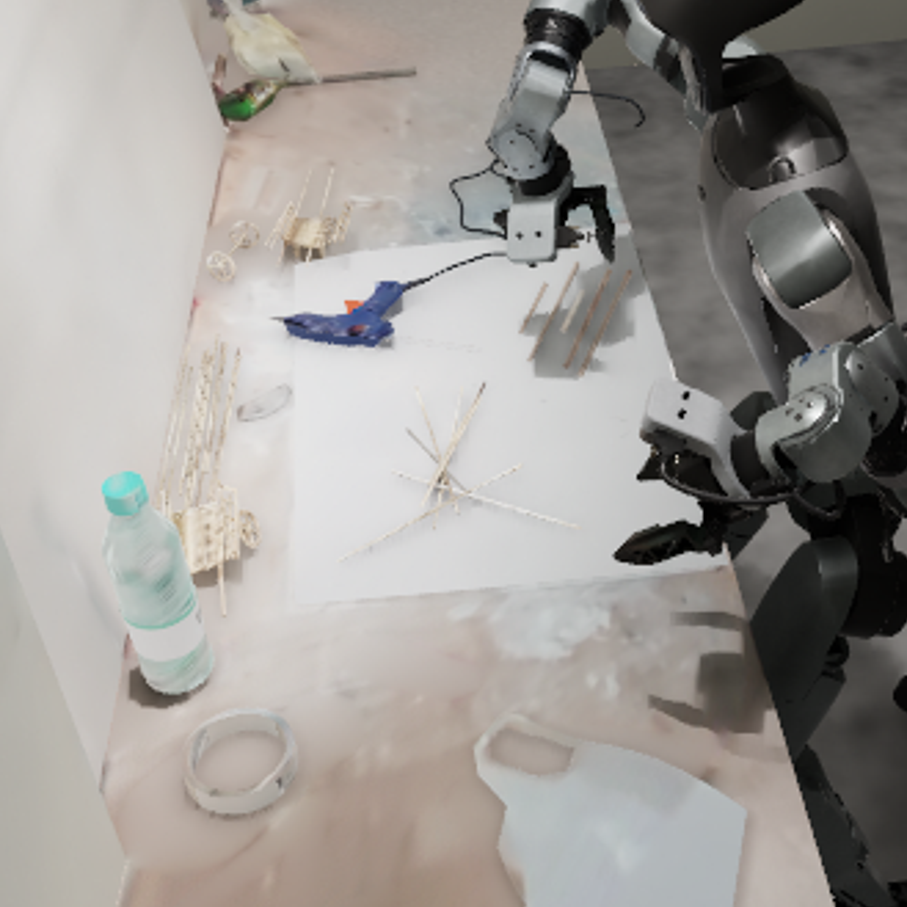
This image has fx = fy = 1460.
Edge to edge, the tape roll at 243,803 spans 0.09 metres.
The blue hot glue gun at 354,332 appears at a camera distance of 1.60 metres.
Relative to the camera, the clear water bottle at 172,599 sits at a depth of 1.16 metres.
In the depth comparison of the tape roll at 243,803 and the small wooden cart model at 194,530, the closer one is the tape roll.
